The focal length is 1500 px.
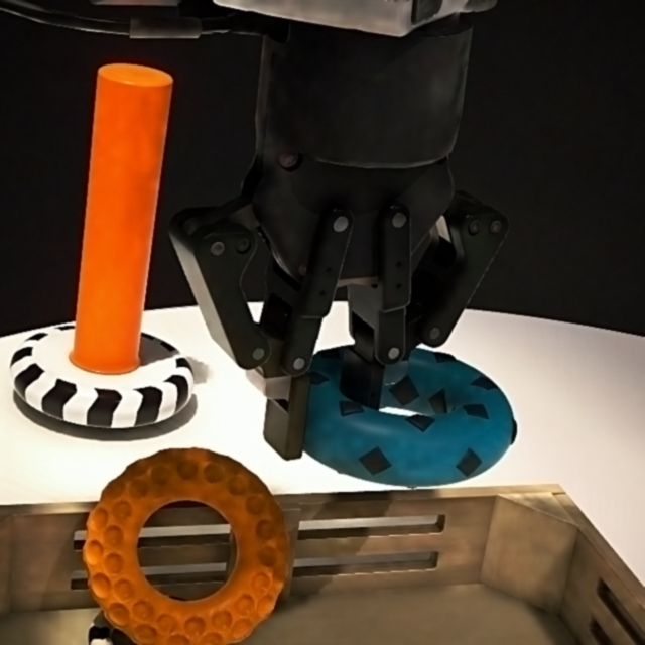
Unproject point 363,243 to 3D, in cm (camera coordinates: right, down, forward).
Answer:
(1.5, -3.0, 55.8)

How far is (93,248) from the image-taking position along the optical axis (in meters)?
0.811

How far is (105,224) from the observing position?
31.60 inches

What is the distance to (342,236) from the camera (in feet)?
1.787

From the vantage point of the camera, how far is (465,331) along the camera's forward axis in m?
1.023

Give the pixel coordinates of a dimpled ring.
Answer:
(252, 524)

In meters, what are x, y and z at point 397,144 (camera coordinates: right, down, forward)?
(0.026, -0.062, 0.517)

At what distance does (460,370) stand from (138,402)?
24.8 cm

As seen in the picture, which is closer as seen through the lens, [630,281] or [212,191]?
[630,281]

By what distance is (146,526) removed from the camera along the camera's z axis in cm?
65.9

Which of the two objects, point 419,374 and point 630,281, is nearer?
point 419,374

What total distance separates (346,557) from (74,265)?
1278 millimetres

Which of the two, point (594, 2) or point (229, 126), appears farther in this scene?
point (229, 126)

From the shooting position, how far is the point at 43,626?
65.2 cm

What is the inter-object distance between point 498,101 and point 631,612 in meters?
0.992

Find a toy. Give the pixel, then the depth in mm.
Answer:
[142,387], 824 mm

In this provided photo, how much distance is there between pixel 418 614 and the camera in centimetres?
69.7

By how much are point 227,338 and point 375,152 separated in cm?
8.8

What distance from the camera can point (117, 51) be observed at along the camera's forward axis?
182.4cm
